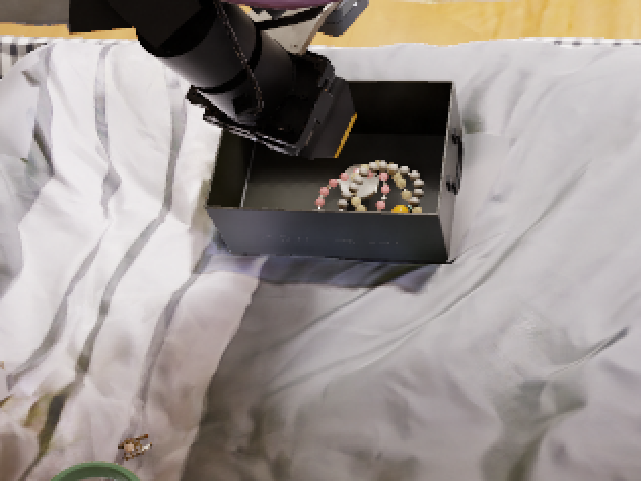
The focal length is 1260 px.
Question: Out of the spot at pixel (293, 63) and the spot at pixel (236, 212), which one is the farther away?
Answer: The spot at pixel (236, 212)

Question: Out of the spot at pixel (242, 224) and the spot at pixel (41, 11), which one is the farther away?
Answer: The spot at pixel (242, 224)

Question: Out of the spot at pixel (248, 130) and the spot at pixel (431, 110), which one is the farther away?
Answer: The spot at pixel (431, 110)

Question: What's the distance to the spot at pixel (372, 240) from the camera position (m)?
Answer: 0.957 m

